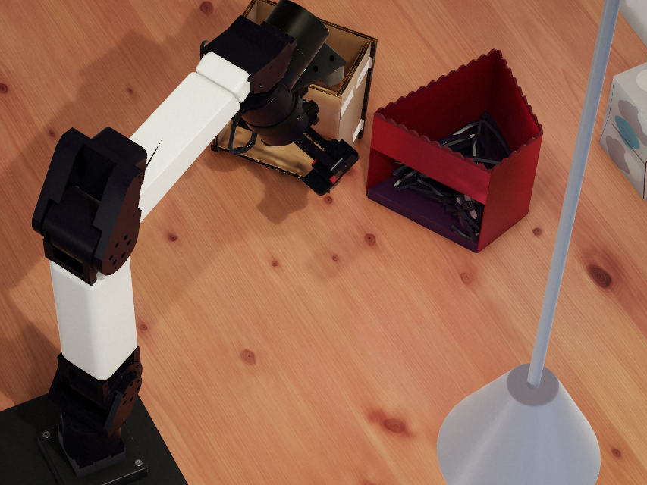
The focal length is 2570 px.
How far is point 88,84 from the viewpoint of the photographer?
10.110ft

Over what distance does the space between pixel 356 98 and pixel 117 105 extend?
308 mm

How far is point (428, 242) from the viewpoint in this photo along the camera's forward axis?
296.4 centimetres

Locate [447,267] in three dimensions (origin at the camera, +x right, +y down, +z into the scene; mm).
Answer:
(142, 29, 2943)

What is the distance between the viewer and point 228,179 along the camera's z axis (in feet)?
9.857

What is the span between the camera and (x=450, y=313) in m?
2.905

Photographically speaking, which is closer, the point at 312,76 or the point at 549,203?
the point at 312,76

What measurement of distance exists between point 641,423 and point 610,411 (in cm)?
3.5

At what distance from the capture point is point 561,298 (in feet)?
9.595

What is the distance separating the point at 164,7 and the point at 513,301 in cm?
59.8

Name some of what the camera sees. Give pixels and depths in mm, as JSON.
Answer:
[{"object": "dark red container", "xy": [431, 159], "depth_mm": 2877}]

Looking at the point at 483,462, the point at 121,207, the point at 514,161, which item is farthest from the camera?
the point at 514,161

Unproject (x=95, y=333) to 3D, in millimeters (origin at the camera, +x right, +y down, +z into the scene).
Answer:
(-223, 90, 2514)

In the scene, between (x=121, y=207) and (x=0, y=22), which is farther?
(x=0, y=22)

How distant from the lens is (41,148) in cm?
301.9

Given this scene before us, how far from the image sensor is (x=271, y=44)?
2.536 m

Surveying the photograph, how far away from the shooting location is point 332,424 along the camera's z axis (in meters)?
2.806

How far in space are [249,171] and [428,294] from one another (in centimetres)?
26.8
